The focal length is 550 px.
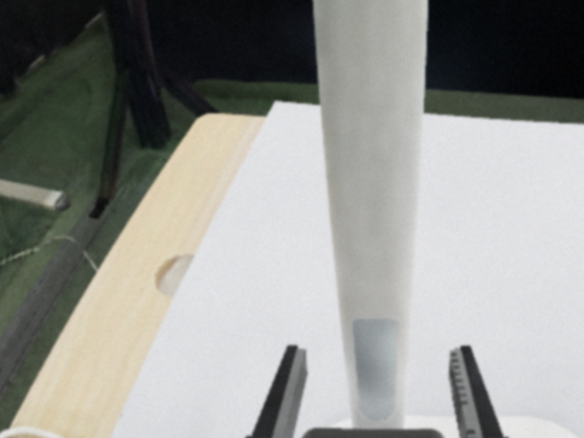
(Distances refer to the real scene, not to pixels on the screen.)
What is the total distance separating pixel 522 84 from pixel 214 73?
0.84m

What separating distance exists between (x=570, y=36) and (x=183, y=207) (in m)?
1.05

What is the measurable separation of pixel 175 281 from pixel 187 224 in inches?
2.36

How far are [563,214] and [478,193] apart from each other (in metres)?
0.08

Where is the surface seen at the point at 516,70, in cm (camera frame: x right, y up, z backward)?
(55.6, 36.3, -124.0)

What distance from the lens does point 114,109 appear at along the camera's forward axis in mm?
1462

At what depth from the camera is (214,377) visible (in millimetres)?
382

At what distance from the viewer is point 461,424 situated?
15.0 cm

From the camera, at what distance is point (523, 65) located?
4.017 ft

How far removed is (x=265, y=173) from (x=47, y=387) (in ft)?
0.94

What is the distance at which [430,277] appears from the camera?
0.42m

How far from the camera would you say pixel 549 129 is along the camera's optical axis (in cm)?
53.8

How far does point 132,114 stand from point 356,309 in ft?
5.08

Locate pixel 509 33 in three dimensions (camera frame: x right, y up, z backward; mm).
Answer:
(519, 440, -1181)

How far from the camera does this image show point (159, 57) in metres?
1.49

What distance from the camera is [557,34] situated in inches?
44.69

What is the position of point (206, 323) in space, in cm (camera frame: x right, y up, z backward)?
(-6.7, -8.1, -41.6)

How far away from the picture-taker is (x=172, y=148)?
5.411 feet
